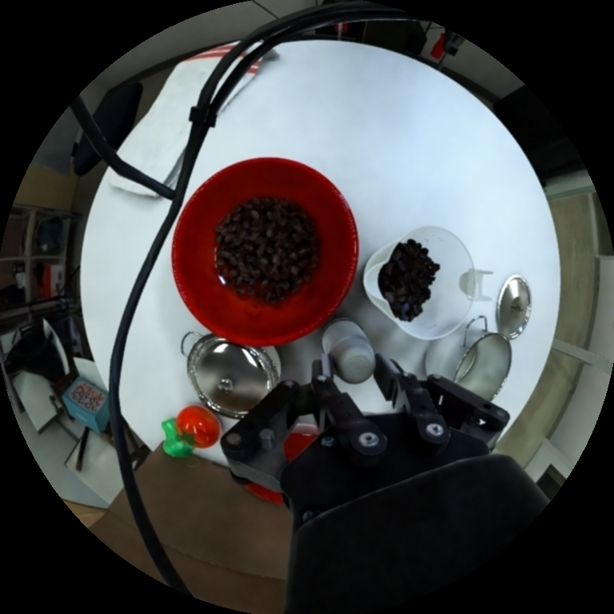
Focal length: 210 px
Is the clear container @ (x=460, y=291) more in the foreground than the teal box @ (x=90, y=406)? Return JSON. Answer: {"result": true}
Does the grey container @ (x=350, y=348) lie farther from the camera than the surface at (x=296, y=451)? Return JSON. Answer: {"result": false}
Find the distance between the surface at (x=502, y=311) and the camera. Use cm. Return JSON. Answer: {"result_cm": 21.7}
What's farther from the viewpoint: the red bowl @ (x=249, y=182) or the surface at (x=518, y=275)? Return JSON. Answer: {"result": "surface at (x=518, y=275)"}
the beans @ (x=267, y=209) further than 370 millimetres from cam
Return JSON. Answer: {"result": false}
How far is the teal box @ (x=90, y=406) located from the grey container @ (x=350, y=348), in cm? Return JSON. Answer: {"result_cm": 118.6}
